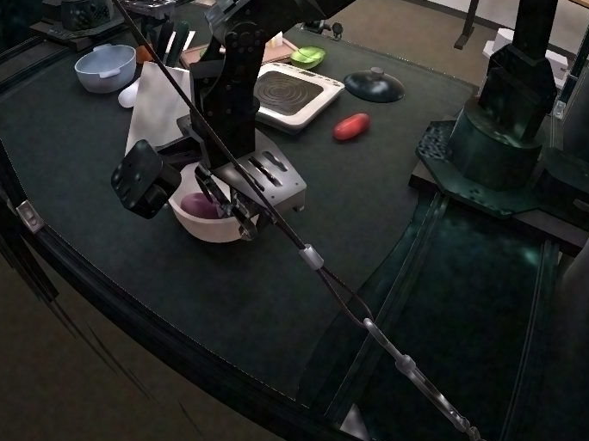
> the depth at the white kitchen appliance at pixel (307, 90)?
approx. 63.1 centimeters
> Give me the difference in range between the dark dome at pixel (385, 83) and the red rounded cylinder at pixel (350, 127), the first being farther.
approx. 11.0 centimeters
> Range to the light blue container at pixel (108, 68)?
approx. 71.9 centimeters
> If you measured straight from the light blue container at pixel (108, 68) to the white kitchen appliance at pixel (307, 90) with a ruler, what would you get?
approx. 42.4 centimeters
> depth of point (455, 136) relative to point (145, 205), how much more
approx. 21.1 centimeters
